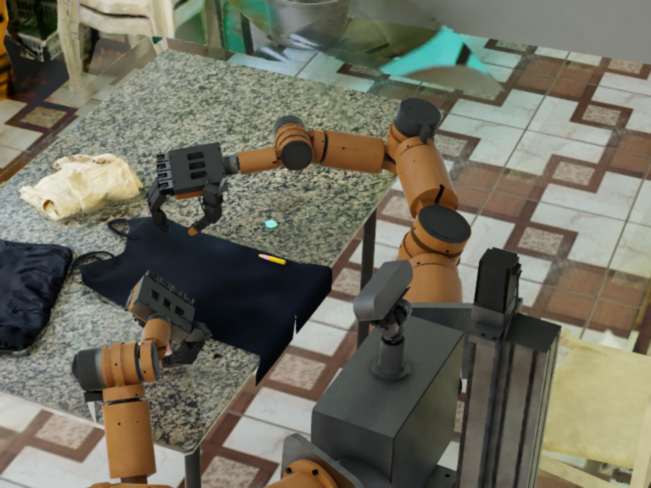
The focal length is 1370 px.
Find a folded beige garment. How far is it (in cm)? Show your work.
Position in the image: (94, 181)
Edge pixels: (27, 202), (130, 166)
Size in the image = sqrt((130 - 27)**2 + (202 - 166)**2) = 109 px
Actual size ~ 26.4 cm
Distance from the camera = focal length * actual size / size in the image = 1370 * 26.4 / 109 = 331.8 cm
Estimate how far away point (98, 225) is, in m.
3.257
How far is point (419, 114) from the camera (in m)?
3.058
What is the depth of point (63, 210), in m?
3.264
